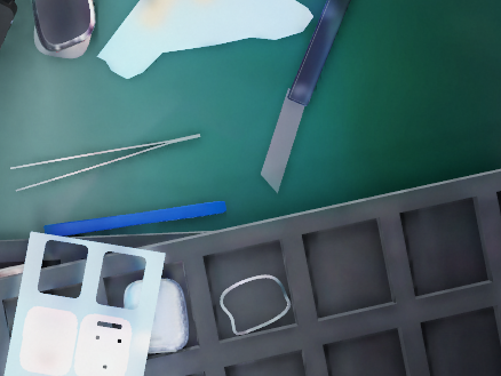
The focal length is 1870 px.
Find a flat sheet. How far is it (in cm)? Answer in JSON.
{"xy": [49, 328], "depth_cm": 127.3}
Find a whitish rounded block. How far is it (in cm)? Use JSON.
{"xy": [173, 330], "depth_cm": 128.5}
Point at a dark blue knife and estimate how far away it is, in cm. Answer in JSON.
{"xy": [299, 87], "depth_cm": 133.0}
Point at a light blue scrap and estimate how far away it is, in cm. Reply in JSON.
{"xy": [196, 8], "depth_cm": 132.8}
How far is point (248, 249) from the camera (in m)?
1.306
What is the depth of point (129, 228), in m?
1.325
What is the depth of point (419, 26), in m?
1.342
